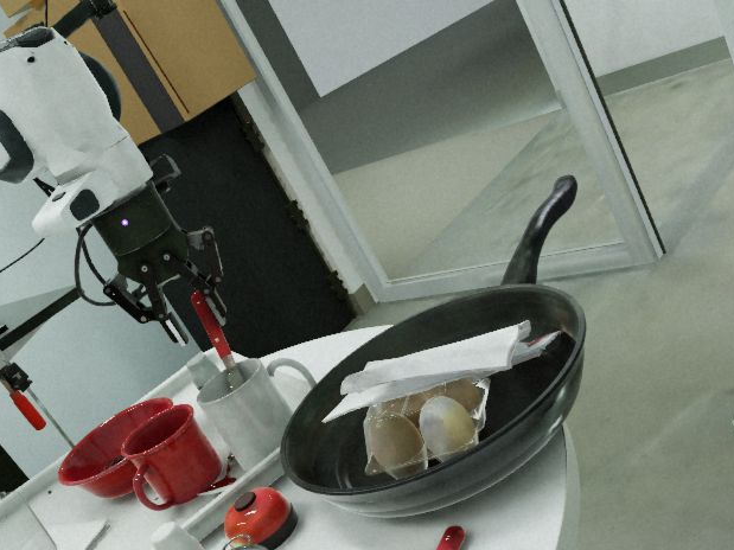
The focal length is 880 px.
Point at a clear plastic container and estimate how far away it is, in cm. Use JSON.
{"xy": [17, 532], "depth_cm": 95.6}
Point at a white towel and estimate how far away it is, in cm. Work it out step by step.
Location: (439, 360)
Endpoints: (434, 347), (444, 383)
Size in the image = sqrt((444 - 434)^2 + (383 - 347)^2) = 37 px
Physical size ≈ 3.2 cm
Depth = focal length * physical size / size in the image = 880 * 3.2 / 37 = 76.1 cm
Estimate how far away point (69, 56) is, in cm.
84.6
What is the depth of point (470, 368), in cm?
70.7
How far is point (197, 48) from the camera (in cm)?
272.8
